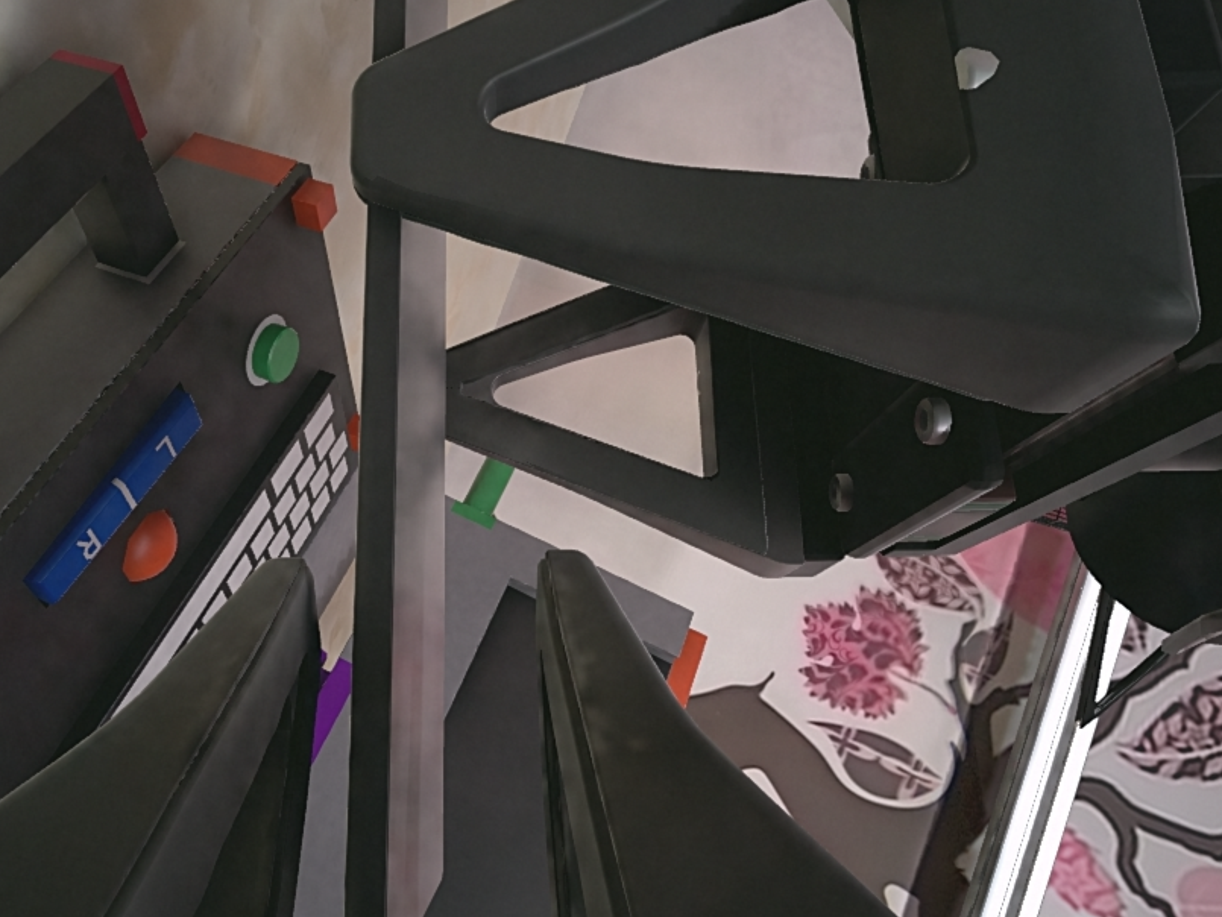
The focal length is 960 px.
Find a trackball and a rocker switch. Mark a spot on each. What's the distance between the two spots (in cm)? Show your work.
Trackball: at (151, 562), depth ≈ 25.4 cm
Rocker switch: at (78, 542), depth ≈ 22.3 cm
Gap across the image ≈ 1.0 cm
Depth gap = 25.4 − 22.3 = 3.1 cm
Straight-line distance = √(gap across the image² + depth gap²) = √(1.0² + 3.1²) = 3.3 cm
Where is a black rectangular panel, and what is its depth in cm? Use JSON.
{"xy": [399, 362], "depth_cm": 10.3}
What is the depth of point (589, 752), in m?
0.065
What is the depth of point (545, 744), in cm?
9.6
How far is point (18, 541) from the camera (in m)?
0.209
